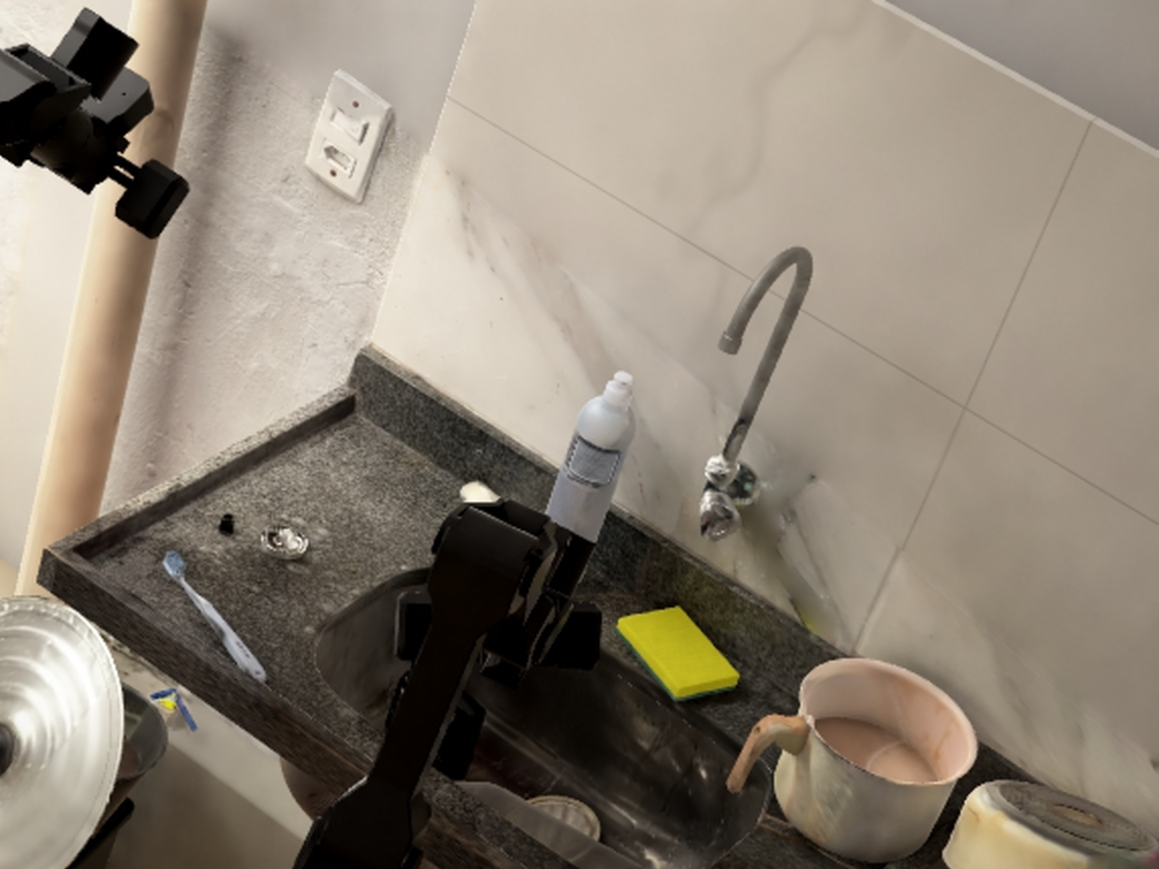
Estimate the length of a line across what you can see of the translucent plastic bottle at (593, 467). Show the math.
Physical size ≈ 5.6 cm
Edge pixels: (564, 457), (619, 477)
Size in the image = √((619 - 564)² + (477 - 457)²) = 59 px
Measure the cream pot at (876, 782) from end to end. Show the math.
Physical size ≈ 15.7 cm
Edge pixels: (796, 716), (943, 805)
Size in the image = √((943 - 796)² + (805 - 716)²) = 172 px
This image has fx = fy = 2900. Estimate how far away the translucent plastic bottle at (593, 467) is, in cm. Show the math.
Distance = focal length · physical size / size in the image = 2900 · 5.6 / 59 = 275.3 cm
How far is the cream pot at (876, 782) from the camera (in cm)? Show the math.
Distance = focal length · physical size / size in the image = 2900 · 15.7 / 172 = 264.7 cm
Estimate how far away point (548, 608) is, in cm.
244.6
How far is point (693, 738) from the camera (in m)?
2.774
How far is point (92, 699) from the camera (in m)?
3.067
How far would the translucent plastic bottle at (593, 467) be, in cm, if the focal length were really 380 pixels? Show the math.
Distance = focal length · physical size / size in the image = 380 · 5.6 / 59 = 36.1 cm
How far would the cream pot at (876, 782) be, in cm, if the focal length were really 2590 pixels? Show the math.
Distance = focal length · physical size / size in the image = 2590 · 15.7 / 172 = 236.4 cm
